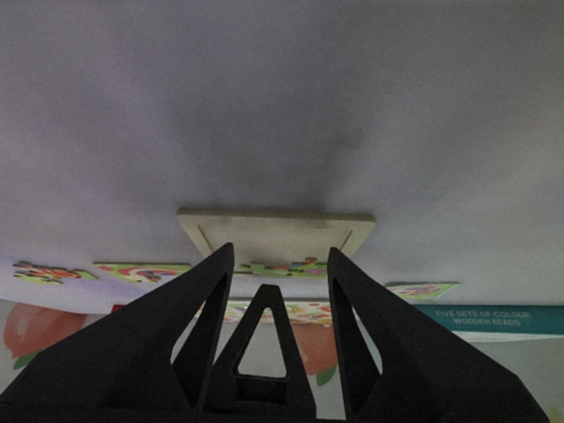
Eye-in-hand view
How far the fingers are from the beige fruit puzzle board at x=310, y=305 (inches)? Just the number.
8.4
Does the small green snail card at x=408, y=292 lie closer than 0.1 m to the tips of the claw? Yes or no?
No.
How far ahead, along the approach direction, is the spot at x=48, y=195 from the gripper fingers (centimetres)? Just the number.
1.1
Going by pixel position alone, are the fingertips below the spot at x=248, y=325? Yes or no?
No.
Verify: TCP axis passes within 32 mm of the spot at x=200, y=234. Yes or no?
No.
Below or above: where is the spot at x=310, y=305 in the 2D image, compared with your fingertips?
Below.
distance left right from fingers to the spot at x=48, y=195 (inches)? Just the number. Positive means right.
-4.7
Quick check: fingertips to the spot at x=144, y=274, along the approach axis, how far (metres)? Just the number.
0.061
